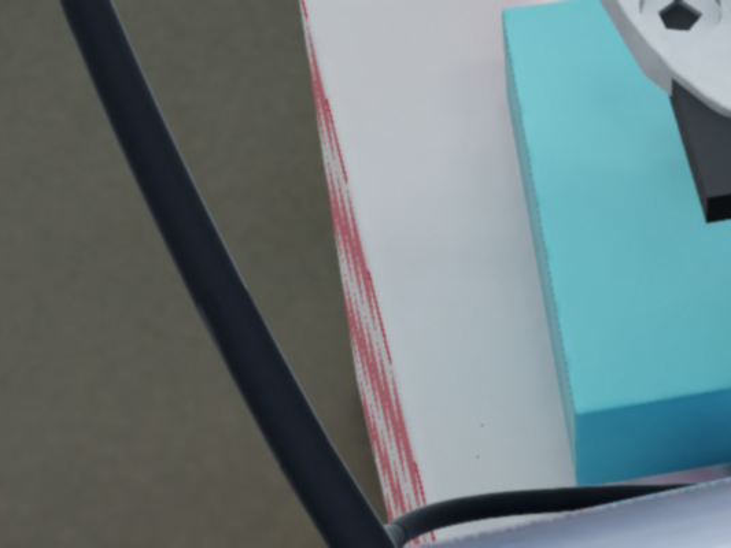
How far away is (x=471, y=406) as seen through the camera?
0.966m

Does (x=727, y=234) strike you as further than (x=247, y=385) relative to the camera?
Yes

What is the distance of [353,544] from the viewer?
397mm

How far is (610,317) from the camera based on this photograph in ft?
3.025

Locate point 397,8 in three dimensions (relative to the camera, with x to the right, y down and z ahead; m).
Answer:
(0.013, -0.111, 1.084)

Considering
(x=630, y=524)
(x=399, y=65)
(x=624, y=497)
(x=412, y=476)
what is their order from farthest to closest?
(x=399, y=65), (x=412, y=476), (x=624, y=497), (x=630, y=524)

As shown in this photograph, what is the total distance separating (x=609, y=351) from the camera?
2.998ft

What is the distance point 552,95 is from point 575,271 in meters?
0.083

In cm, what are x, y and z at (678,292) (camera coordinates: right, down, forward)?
(11.2, 0.7, 92.6)

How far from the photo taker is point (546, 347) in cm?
97.9

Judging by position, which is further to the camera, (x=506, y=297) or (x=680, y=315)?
(x=506, y=297)

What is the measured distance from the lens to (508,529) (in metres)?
0.449

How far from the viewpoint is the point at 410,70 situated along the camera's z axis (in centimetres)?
106.4

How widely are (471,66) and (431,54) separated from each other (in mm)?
18

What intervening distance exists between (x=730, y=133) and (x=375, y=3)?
58.4cm

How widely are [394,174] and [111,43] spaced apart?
0.573 metres

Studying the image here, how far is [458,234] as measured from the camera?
1013 mm

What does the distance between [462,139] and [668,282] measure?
14.4 centimetres

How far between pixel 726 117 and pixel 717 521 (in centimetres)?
10.8

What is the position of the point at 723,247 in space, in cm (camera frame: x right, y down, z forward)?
(13.0, -1.0, 93.6)

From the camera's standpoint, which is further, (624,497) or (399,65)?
(399,65)

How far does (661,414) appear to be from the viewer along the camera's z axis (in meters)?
0.909

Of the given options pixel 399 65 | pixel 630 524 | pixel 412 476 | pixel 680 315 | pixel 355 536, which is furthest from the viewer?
pixel 399 65
